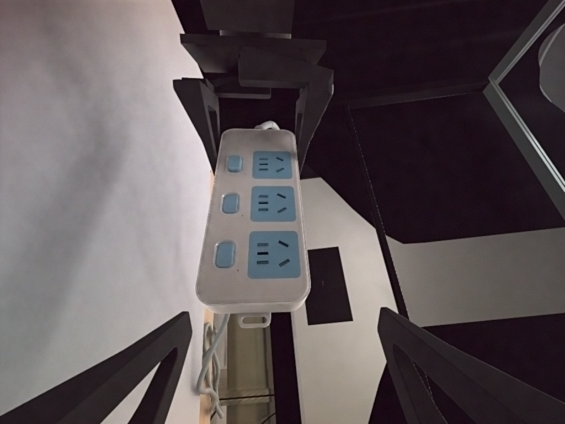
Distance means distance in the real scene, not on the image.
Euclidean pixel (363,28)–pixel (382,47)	0.166 m
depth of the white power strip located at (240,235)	0.159 m
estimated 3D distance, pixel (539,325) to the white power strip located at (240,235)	1.829 m
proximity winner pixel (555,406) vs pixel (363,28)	pixel (555,406)
